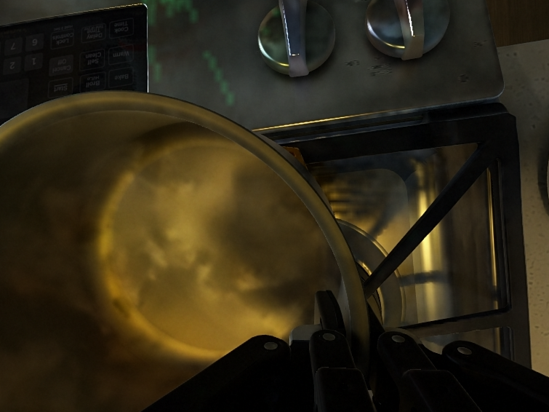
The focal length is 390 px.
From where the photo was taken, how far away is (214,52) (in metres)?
0.27

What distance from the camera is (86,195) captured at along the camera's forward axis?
227mm

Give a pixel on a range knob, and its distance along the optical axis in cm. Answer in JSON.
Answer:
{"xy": [300, 21], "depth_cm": 23.5}

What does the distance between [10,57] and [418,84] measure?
310mm

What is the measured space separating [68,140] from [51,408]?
0.416 ft

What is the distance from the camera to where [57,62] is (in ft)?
0.98

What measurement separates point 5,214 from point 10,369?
0.235ft

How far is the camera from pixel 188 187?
9.15 inches

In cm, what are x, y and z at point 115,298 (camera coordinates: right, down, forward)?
(-10.3, 6.0, 25.1)

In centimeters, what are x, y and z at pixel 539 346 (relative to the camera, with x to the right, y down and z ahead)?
(19.8, 10.5, 28.8)

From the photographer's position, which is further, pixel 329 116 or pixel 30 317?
pixel 329 116

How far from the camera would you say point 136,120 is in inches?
6.78

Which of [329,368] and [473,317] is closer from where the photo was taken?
[329,368]

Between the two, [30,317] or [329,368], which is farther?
[30,317]

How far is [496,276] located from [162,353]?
0.24 m

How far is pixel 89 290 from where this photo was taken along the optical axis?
0.792ft

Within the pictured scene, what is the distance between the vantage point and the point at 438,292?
32.2cm

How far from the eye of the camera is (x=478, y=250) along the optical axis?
284 millimetres
